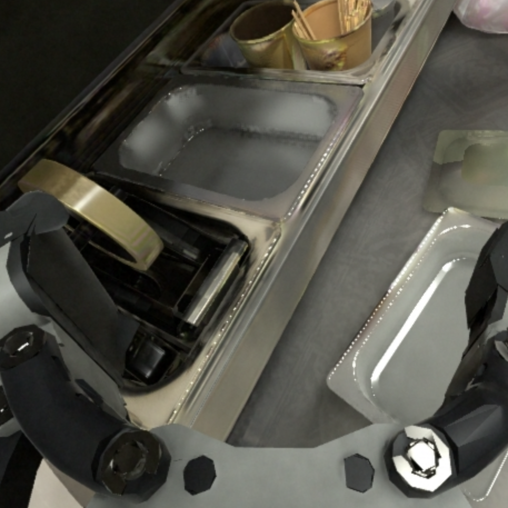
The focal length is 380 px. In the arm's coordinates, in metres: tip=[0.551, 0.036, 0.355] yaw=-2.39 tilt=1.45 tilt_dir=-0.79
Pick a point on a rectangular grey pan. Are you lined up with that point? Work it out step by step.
Rectangular grey pan: at (241, 146)
Going straight down, the gripper lands at: (383, 406)
Error right in the image: about -0.119 m
Error up in the image: about 0.281 m
Image right, in the arm's axes = (cos(yaw), sin(yaw)) = (cos(-2.39), sin(-2.39)) = (-0.731, -0.683)
Image up, in the arm's axes = (-sin(yaw), cos(yaw)) = (0.683, -0.731)
Move = error right * image right + error up * image up = -0.119 * (-0.731, -0.683) + 0.281 * (0.683, -0.731) = (0.279, -0.124) m
Target = tip + move = (0.551, 0.036) + (0.279, -0.124) = (0.830, -0.088) m
Distance to move = sqrt(0.279^2 + (-0.124)^2) = 0.305 m
Lined up (within 0.02 m)? 0.305 >= 0.02, so no
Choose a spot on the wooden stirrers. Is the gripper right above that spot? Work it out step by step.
Wooden stirrers: at (347, 13)
Going straight down, the gripper lands at: (383, 406)
Error right in the image: about 0.035 m, ignoring height (the point only appears left of the landing spot because of the viewpoint)
Error up in the image: about 0.332 m
Image right, in the arm's axes = (cos(yaw), sin(yaw)) = (cos(-2.39), sin(-2.39)) = (-0.731, -0.683)
Image up, in the arm's axes = (-sin(yaw), cos(yaw)) = (0.683, -0.731)
Move = error right * image right + error up * image up = 0.035 * (-0.731, -0.683) + 0.332 * (0.683, -0.731) = (0.201, -0.267) m
Target = tip + move = (0.551, 0.036) + (0.201, -0.267) = (0.752, -0.231) m
Distance to move = sqrt(0.201^2 + (-0.267)^2) = 0.334 m
Lined up (within 0.02 m)? 0.334 >= 0.02, so no
